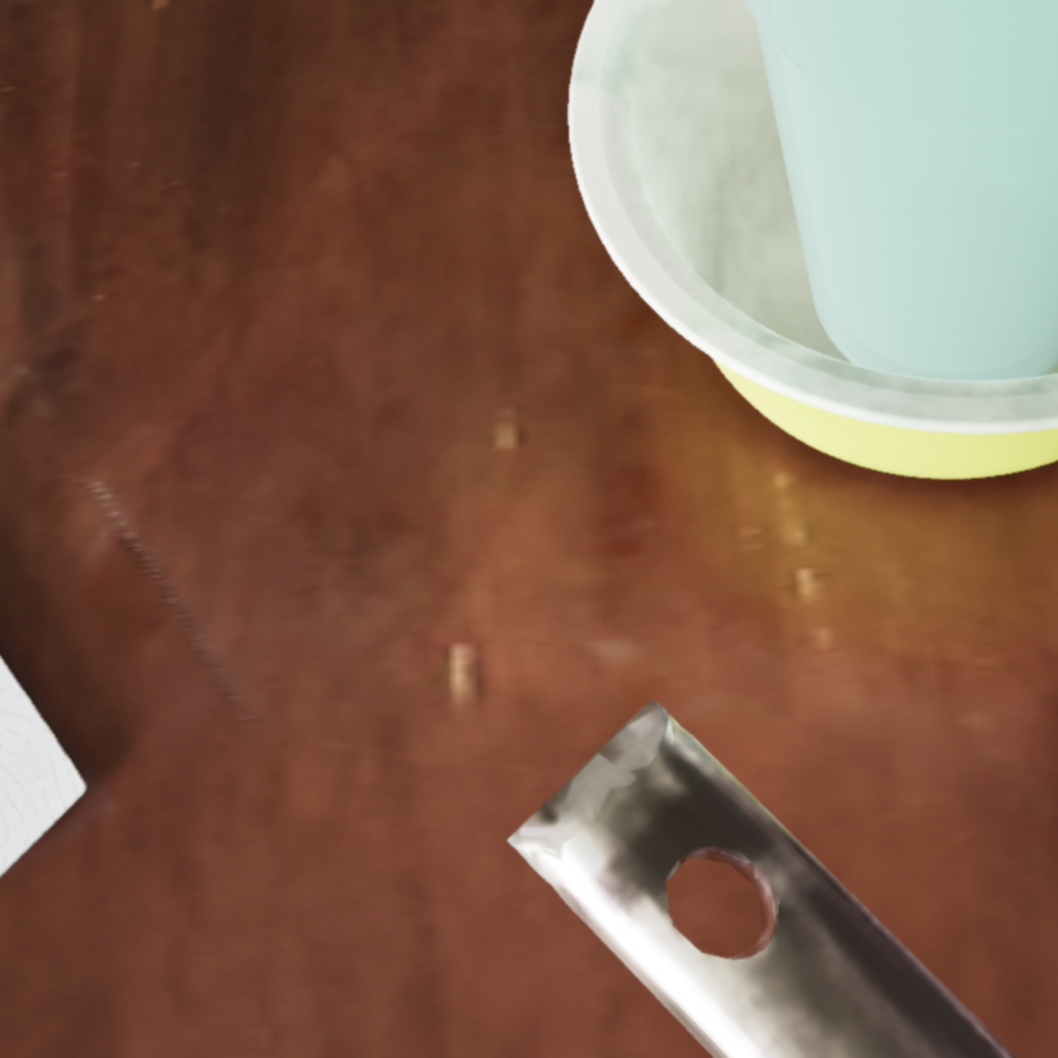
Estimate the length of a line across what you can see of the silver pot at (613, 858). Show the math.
True span: about 2.2 cm
Edges: (684, 1026), (834, 876)
Apparent span = sqrt((834 - 684)^2 + (1026 - 876)^2) = 212 px
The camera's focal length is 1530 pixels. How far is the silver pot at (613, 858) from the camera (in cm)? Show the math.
Distance from the camera = focal length * true span / apparent span = 1530 * 2.2 / 212 = 15.9 cm
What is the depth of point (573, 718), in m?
0.286
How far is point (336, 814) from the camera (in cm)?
28.7
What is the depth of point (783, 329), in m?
0.309
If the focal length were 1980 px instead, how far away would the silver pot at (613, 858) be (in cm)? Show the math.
Distance from the camera = focal length * true span / apparent span = 1980 * 2.2 / 212 = 20.5 cm
